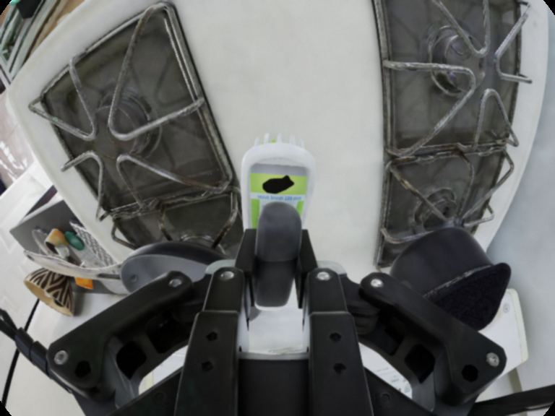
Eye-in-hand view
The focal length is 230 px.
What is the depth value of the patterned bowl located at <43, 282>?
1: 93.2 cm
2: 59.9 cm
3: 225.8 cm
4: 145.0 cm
2
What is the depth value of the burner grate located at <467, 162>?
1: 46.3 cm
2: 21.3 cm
2
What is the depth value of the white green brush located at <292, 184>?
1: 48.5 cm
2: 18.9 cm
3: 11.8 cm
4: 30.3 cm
3
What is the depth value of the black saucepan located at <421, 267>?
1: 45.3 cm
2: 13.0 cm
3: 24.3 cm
3
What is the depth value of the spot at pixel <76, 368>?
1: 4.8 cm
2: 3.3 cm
2
